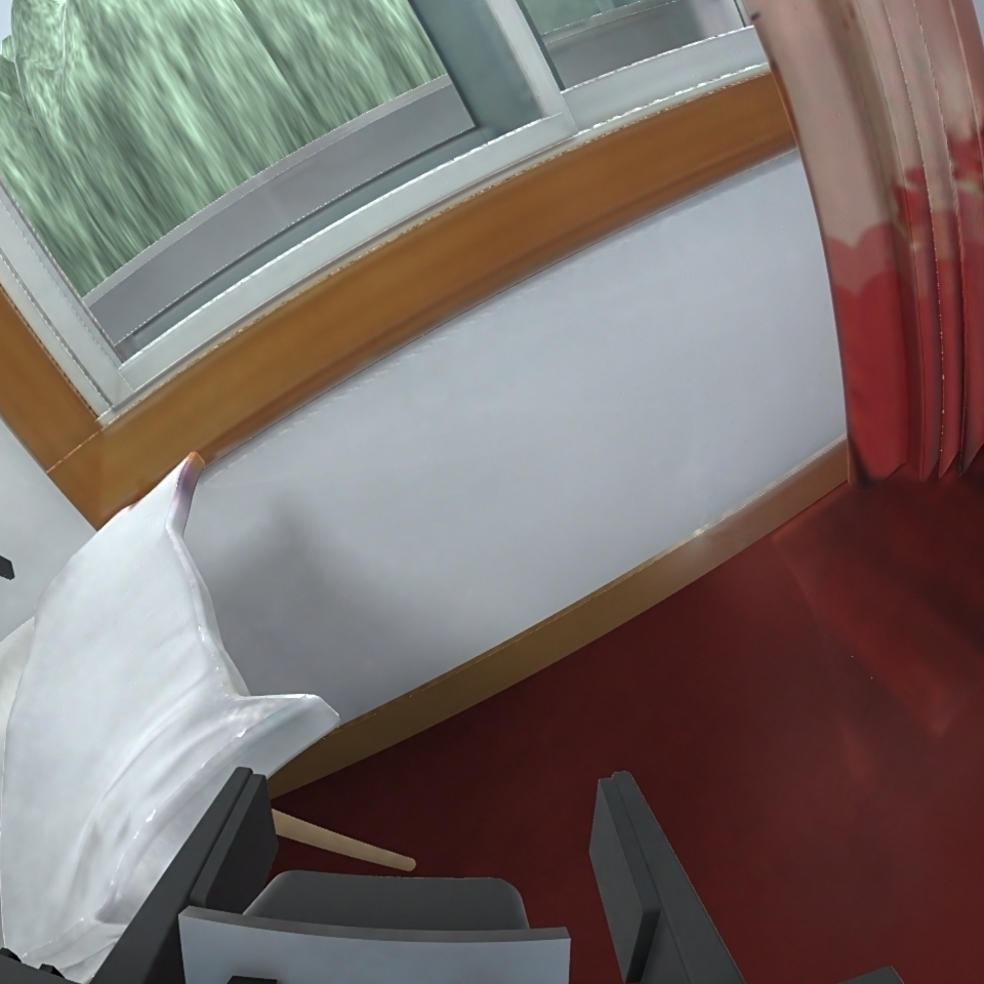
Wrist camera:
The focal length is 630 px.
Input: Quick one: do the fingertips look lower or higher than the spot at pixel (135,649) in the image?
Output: Lower
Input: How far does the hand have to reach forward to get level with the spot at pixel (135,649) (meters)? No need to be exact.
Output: ~0.28 m
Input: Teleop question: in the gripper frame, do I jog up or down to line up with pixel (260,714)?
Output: Down
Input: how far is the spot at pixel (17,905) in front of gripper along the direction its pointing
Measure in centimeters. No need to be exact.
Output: ~10 cm
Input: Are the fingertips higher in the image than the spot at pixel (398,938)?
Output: Yes
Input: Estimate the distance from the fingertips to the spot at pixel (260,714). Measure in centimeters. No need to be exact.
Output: ~16 cm
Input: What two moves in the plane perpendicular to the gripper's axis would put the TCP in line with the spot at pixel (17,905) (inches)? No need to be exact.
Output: Left 11 in / down 8 in
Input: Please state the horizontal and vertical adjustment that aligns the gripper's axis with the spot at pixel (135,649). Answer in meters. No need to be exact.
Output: Left 0.23 m / down 0.09 m
